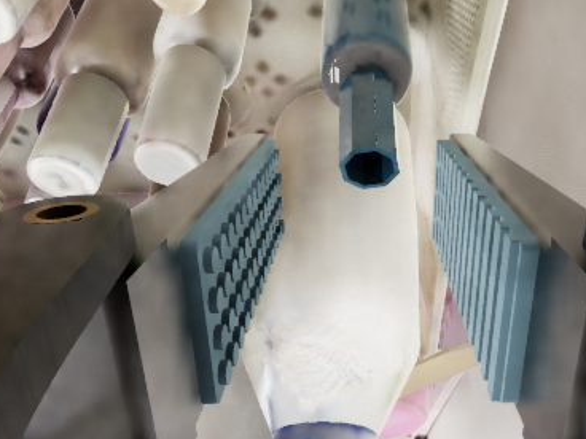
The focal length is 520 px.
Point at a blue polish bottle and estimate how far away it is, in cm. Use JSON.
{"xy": [370, 54], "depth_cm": 14.8}
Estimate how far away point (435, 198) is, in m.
0.113
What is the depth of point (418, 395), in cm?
25.1
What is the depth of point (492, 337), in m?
0.065
